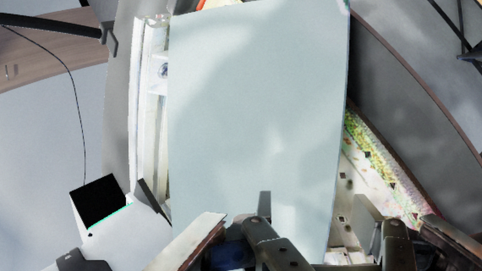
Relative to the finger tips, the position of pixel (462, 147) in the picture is higher.
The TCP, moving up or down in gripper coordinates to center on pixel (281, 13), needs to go 0.12 meters up.
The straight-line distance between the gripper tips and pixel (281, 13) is 0.12 meters.
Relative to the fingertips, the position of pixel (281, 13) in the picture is higher.
